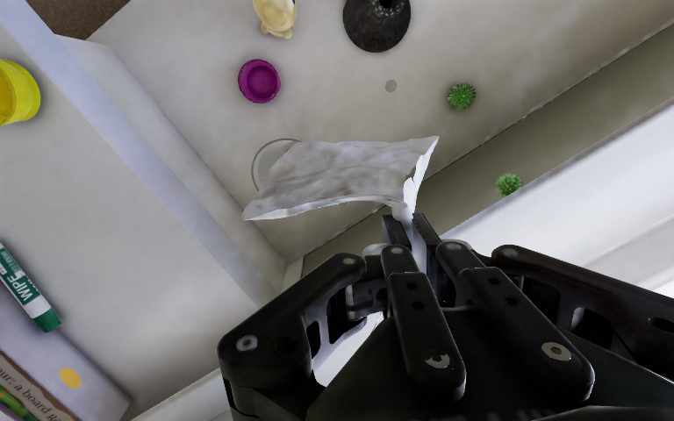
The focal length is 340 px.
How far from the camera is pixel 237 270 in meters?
0.398

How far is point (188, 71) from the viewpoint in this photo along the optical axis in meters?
0.506

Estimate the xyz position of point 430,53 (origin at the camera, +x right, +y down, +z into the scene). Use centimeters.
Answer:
(13.8, -23.2, 50.4)

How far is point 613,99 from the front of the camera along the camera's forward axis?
0.410 m

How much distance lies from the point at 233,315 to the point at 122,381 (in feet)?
0.574

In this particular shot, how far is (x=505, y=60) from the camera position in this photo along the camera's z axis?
1.670 ft

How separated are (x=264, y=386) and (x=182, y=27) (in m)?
0.545

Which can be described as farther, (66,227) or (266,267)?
(266,267)

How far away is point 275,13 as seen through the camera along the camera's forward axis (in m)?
0.371

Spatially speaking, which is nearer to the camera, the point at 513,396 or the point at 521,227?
the point at 513,396

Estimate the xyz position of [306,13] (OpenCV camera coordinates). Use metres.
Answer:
(-0.043, -0.280, 0.484)

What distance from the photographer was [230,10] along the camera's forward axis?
48.1 centimetres

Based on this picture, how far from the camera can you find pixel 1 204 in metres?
0.346

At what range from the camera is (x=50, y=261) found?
36.8 cm

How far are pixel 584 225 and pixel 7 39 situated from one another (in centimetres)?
52.1

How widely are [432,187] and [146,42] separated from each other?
46.7 centimetres

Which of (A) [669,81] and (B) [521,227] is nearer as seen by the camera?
(B) [521,227]

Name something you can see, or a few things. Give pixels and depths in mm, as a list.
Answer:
- green spiky ball (464, 101): 494 mm
- purple cup (265, 80): 507 mm
- white paper towel (361, 174): 215 mm
